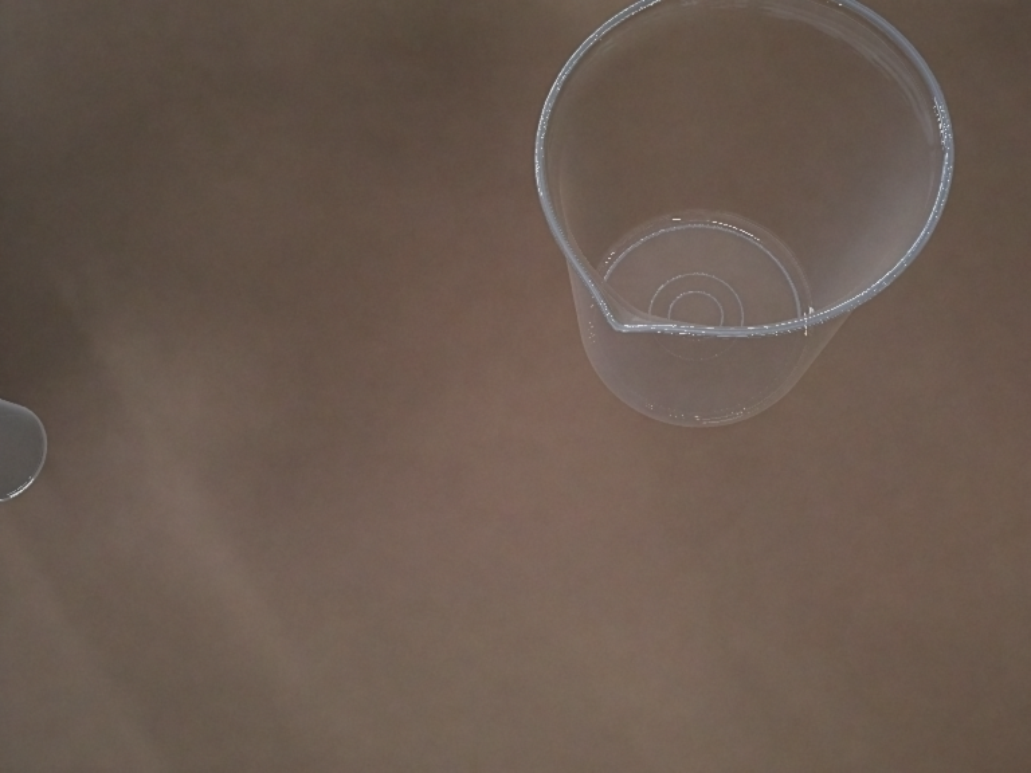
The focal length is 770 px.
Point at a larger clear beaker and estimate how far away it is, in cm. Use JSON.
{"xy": [704, 302], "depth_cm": 23.5}
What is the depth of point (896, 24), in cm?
25.4
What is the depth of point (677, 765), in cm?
20.6
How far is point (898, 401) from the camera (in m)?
0.222
